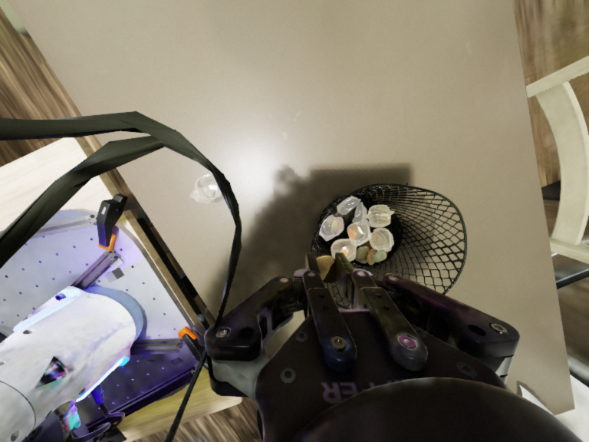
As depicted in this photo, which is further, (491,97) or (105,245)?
(105,245)

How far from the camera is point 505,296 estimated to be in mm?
375

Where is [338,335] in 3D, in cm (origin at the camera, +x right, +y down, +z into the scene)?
(1.7, 4.4, 7.2)

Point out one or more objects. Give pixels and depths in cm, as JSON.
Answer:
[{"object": "black basket", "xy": [393, 216], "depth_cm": 32.8}, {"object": "clear plastic package", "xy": [384, 238], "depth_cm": 30.2}, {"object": "clear plastic wrapper", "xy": [347, 208], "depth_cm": 31.9}]

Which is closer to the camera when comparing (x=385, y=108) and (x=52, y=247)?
(x=385, y=108)

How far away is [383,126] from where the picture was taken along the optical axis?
30.0 cm

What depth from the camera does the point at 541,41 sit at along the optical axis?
1074mm

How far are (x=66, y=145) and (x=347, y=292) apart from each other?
525 millimetres

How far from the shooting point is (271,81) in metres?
0.281

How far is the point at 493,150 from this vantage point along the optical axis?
31.2 centimetres

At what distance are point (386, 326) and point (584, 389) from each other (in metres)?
0.873

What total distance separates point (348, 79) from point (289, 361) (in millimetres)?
350

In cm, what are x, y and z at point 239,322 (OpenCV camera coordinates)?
(-2.4, 4.5, 8.4)

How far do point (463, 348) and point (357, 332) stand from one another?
4.4 cm

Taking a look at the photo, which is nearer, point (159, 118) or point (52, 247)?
point (159, 118)

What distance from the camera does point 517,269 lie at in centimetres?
36.2

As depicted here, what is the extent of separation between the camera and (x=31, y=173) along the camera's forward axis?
0.347 m

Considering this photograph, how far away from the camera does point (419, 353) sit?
0.064 metres
